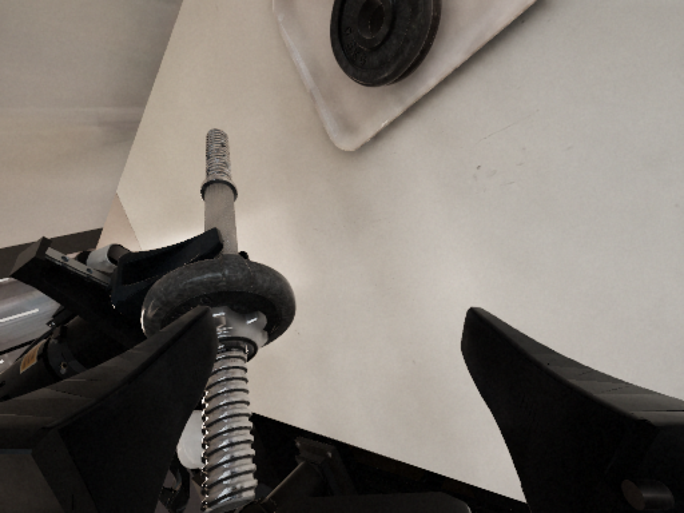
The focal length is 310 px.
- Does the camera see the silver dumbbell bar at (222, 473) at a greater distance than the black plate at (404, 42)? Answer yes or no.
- no
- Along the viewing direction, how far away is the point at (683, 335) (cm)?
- It's 20.7 cm away.
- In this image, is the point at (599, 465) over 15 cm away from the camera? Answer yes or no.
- no
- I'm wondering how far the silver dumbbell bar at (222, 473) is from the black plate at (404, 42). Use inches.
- The distance is about 11.5 in.
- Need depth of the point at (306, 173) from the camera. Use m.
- It's roughly 0.397 m from the lens.
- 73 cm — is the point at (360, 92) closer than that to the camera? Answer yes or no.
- yes
